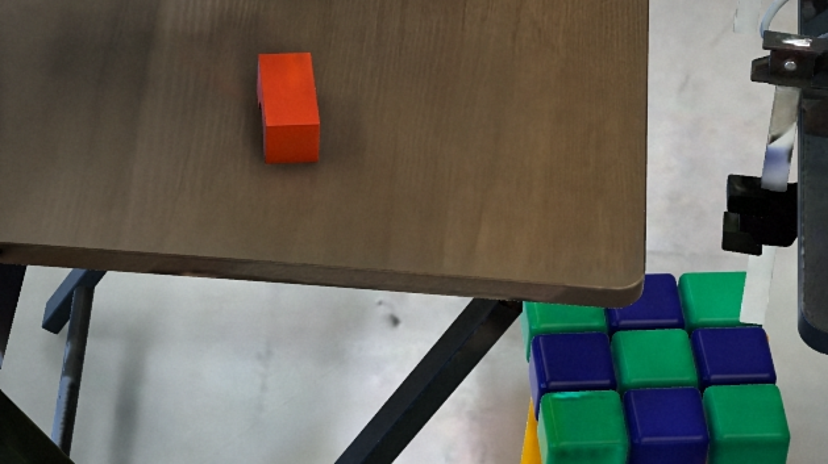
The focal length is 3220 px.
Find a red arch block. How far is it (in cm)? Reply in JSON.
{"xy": [288, 134], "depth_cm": 175.9}
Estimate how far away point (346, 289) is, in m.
2.687
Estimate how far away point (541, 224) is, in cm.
175.9
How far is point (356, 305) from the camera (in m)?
2.674
